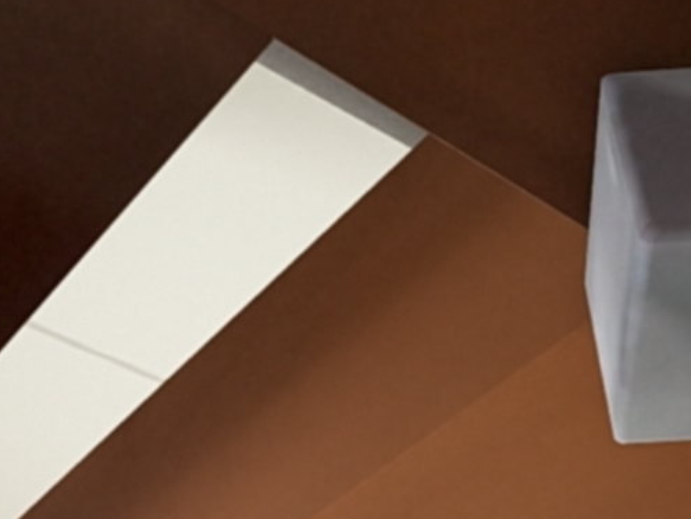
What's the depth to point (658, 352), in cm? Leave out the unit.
12
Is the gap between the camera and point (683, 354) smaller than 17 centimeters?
Yes
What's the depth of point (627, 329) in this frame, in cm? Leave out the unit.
11
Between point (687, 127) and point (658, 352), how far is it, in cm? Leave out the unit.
2
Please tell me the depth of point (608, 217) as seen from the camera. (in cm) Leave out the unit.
12
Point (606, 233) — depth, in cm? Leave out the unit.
12
